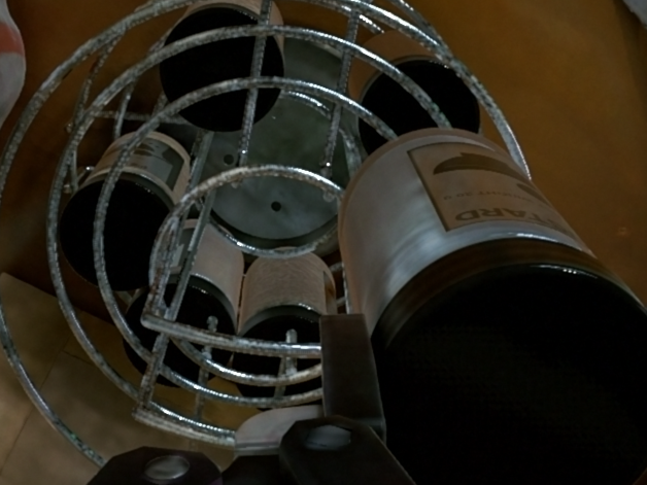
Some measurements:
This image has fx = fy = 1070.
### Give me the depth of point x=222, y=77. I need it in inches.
about 15.2 in

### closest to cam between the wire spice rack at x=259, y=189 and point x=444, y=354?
point x=444, y=354

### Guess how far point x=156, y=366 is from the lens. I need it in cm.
about 29.4 cm

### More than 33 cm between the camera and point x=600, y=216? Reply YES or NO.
YES

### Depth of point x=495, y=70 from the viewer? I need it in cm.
about 49.6 cm

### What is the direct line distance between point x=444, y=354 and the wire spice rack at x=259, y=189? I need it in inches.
about 13.9 in

